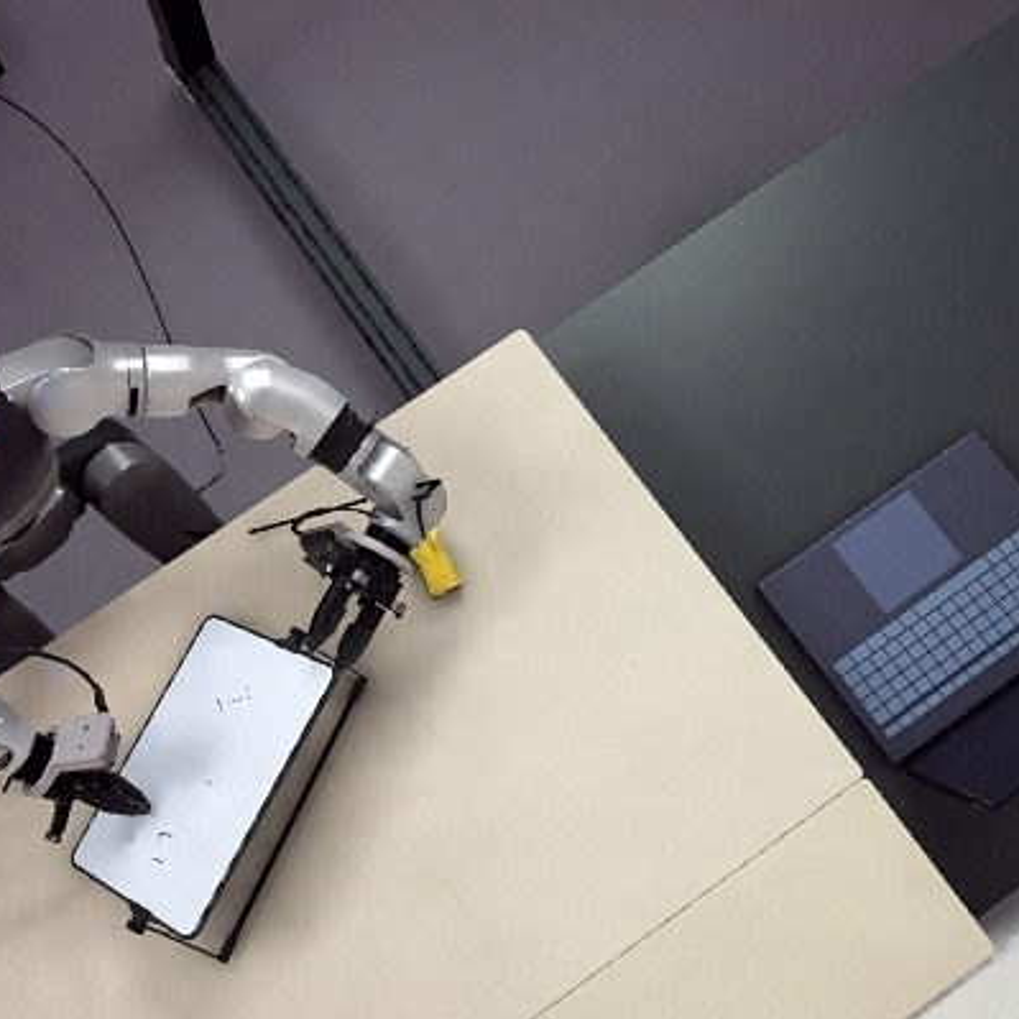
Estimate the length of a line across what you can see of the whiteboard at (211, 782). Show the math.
Actual size ≈ 31.4 cm
Edge pixels: (136, 934), (283, 638)
Apparent size = sqrt((283 - 136)^2 + (934 - 638)^2) = 330 px
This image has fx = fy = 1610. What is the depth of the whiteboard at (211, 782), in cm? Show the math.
Depth = focal length * actual size / apparent size = 1610 * 31.4 / 330 = 153.2 cm
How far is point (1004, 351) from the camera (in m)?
1.838
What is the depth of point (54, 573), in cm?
248.8
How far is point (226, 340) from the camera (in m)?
2.564
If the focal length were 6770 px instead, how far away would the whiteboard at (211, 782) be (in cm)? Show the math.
Depth = focal length * actual size / apparent size = 6770 * 31.4 / 330 = 644.2 cm
